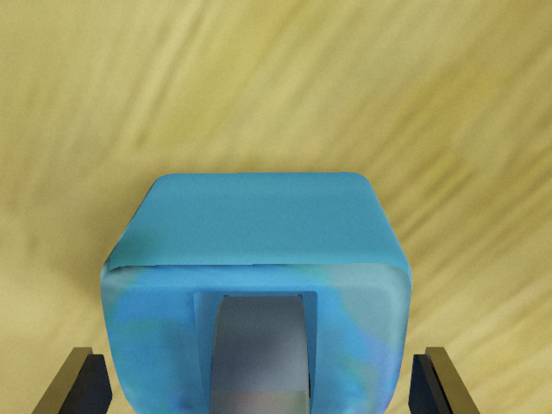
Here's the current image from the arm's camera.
<question>What distance separates the spot at [141, 210] from the spot at [76, 350]?
Options: 7 cm | 4 cm</question>
<answer>4 cm</answer>
<question>Between the spot at [375, 344] and the spot at [107, 310], how far is it?
Options: 2 cm | 5 cm</question>
<answer>5 cm</answer>
<question>What's the distance to the spot at [107, 310] from the camera position?
Options: 13 cm | 8 cm | 23 cm</question>
<answer>8 cm</answer>
<question>Is the spot at [210, 176] nearer the camera than the spot at [238, 400] is?
Options: No | Yes</question>
<answer>No</answer>
<question>From this vantage point, how far off is the spot at [140, 303]?
Options: 13 cm | 4 cm | 22 cm | 7 cm</question>
<answer>7 cm</answer>
